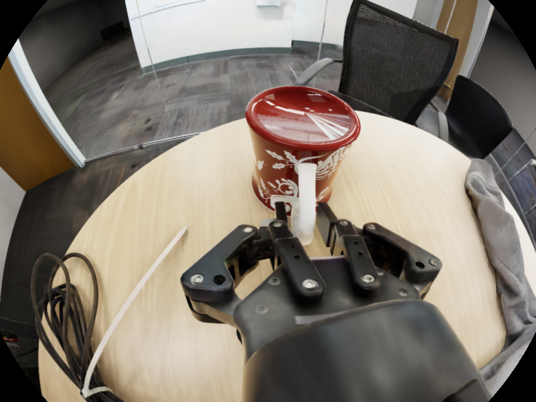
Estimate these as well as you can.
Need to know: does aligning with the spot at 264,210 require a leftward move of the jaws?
Yep.

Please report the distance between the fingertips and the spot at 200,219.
3.9 inches.

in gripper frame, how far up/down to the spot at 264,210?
Down: 0.5 inches.

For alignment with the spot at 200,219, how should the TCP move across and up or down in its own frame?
Left: 3.8 inches and down: 0.8 inches.

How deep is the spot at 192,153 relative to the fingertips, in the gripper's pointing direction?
3.9 inches.

